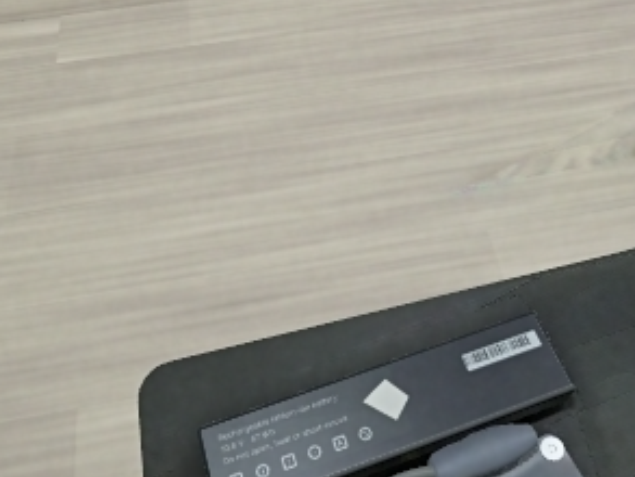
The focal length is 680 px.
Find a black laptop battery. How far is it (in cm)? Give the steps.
Location: (436, 389)
Edge pixels: (364, 369), (399, 463)
Size in pixels = √((399 - 364)² + (463 - 369)²) = 100 px
Real size ≈ 5.4 cm
Depth = focal length · real size / size in pixels = 680 · 5.4 / 100 = 36.7 cm
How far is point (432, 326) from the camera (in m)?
0.425
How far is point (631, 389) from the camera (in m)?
0.400
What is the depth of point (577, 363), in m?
0.409
